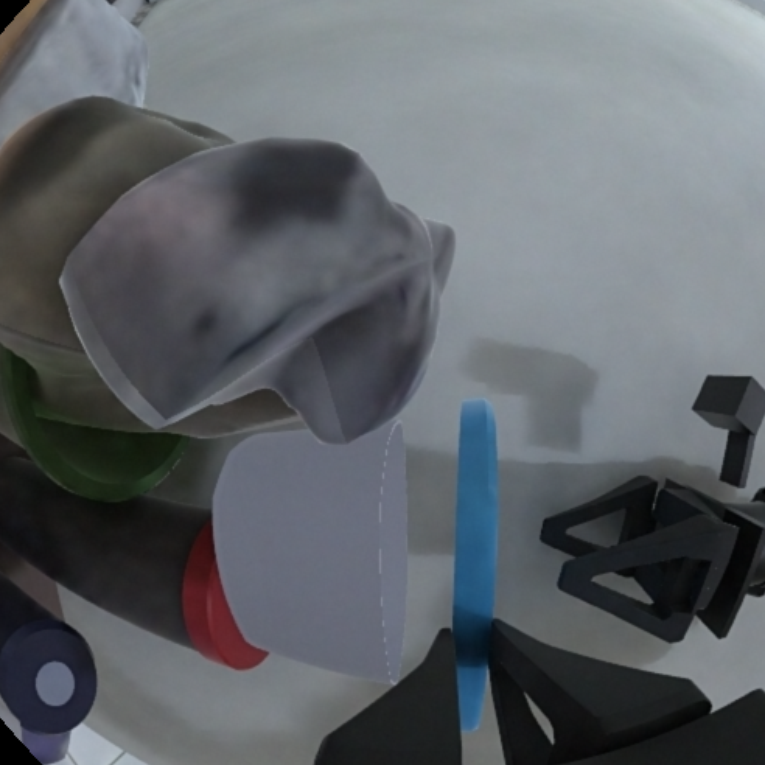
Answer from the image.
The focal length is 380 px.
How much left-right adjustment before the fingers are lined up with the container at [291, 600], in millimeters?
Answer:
For the container at [291, 600]: 70mm to the left.
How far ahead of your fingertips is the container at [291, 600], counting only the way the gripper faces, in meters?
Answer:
Approximately 0.032m.
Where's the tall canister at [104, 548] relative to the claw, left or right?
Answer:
Left, as far as I can tell.
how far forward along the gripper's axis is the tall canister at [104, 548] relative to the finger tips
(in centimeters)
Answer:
Something like 3.6cm.
